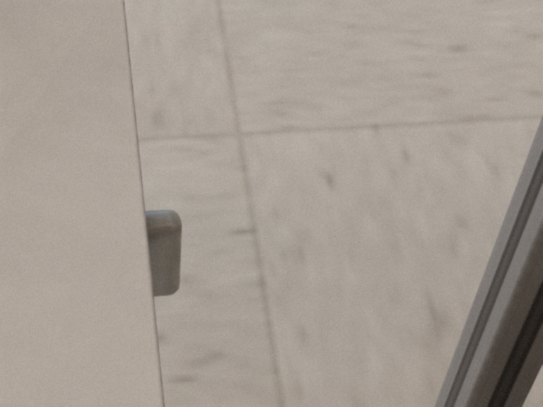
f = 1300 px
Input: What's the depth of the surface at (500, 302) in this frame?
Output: 55.9 centimetres
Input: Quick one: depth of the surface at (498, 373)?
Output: 59.8 centimetres
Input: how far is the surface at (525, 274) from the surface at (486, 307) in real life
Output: 5.2 centimetres
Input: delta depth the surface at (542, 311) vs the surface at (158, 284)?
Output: 20.5 centimetres
